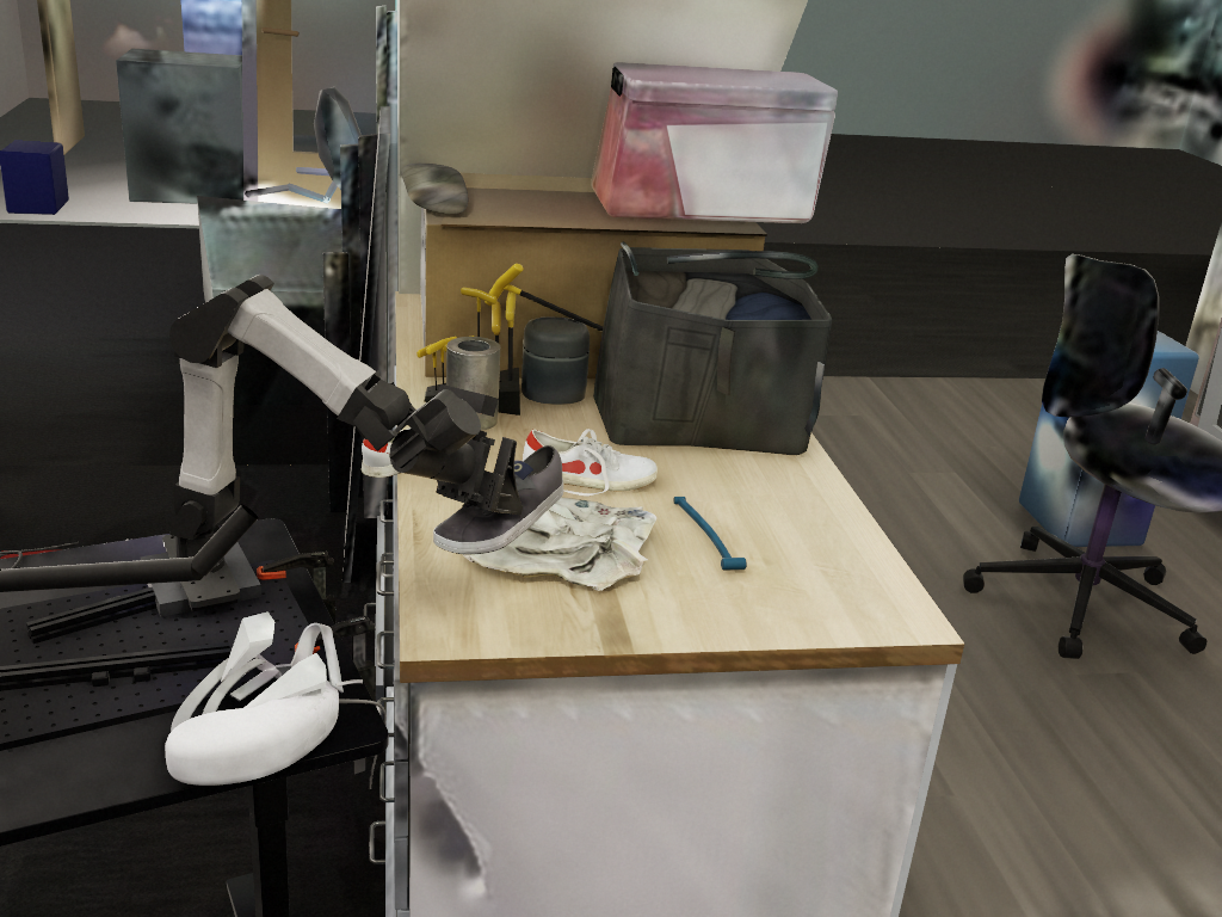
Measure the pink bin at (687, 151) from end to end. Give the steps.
Real size ≈ 47.6 cm
Opposite edges: (598, 151), (822, 174)
Size in pixels = √((822 − 598)² + (174 − 151)²) = 225 px
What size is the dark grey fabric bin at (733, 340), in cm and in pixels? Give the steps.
Real size ≈ 44.4 cm
Opposite edges: (600, 341), (826, 356)
Size in pixels = √((826 − 600)² + (356 − 341)²) = 226 px
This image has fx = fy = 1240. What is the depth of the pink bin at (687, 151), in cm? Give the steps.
Distance from the camera = focal length × real size / size in pixels = 1240 × 47.6 / 225 = 262.3 cm
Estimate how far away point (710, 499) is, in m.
2.155
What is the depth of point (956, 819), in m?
2.764
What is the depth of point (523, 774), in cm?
180.9
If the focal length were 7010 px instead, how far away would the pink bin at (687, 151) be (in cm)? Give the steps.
Distance from the camera = focal length × real size / size in pixels = 7010 × 47.6 / 225 = 1483.0 cm
